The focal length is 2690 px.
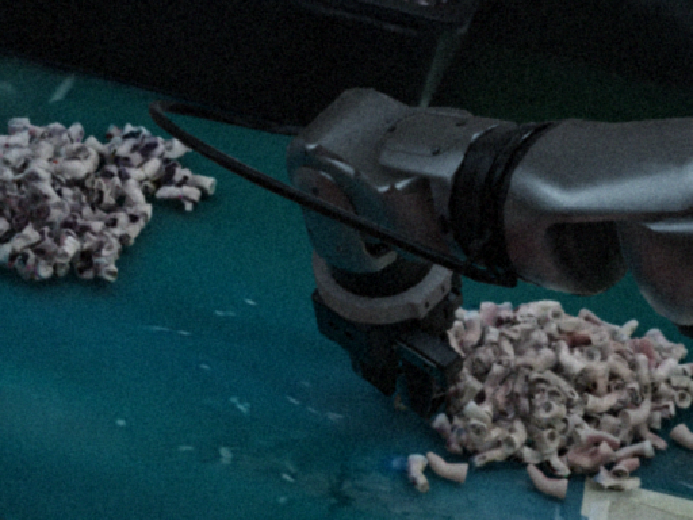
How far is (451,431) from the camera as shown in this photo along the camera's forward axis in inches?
49.47

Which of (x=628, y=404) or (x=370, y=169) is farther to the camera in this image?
(x=628, y=404)

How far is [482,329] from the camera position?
1328 mm

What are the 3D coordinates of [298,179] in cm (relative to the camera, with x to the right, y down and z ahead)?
(-2.0, -3.4, 113.8)

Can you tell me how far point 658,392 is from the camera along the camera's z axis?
4.267ft

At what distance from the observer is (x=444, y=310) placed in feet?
3.96

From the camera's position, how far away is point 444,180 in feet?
3.51

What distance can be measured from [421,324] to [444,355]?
18mm

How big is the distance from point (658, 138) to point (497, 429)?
10.89 inches

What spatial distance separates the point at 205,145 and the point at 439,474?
0.22 metres

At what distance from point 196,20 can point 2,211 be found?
184 millimetres

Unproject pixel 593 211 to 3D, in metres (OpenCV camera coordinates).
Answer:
(0.092, -0.018, 1.006)

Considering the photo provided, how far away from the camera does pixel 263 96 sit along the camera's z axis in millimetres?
1479

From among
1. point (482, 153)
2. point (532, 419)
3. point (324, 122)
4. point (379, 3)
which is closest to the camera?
point (482, 153)

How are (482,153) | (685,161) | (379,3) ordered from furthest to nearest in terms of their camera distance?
(379,3), (482,153), (685,161)

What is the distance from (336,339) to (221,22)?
30.4 centimetres

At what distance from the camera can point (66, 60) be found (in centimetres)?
149.7

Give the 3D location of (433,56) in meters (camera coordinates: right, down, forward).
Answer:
(0.047, -0.110, 1.449)

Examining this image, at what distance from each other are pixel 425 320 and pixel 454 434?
0.08 meters

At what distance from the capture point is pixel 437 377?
118.8 centimetres

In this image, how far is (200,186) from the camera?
1.40 m

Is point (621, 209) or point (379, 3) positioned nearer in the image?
point (621, 209)

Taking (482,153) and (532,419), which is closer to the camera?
(482,153)
